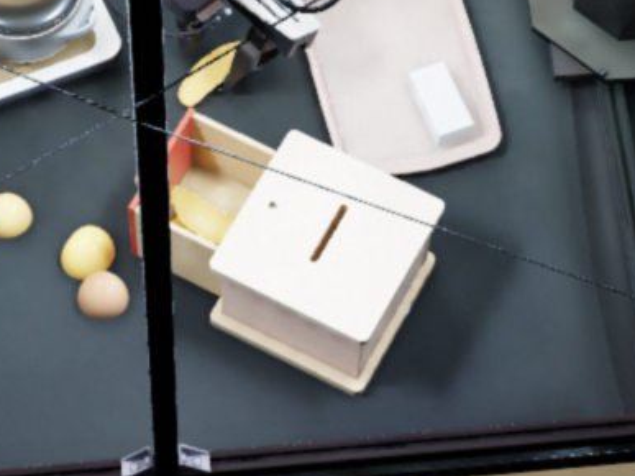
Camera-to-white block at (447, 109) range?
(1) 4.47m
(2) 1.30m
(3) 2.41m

(3)

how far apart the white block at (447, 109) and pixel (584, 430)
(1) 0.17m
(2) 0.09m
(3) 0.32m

(3)

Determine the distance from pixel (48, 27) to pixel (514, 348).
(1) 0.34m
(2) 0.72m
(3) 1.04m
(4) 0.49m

(4)

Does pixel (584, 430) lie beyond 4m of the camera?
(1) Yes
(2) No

(2)

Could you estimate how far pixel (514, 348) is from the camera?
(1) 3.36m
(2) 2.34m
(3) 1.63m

(2)

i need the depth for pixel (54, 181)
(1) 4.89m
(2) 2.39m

(2)

